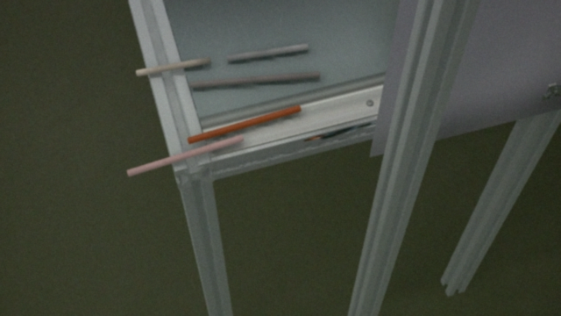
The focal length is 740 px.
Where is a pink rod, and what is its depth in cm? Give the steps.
Pixel: (146, 168)
Edges: (127, 173), (242, 137)
Apparent size = √((242 − 127)² + (173 − 137)²) = 121 px
Actual size ≈ 13.9 cm
Depth = focal length × actual size / apparent size = 740 × 13.9 / 121 = 85.0 cm
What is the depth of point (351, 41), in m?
0.961
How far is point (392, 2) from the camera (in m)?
0.997
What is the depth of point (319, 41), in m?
0.961
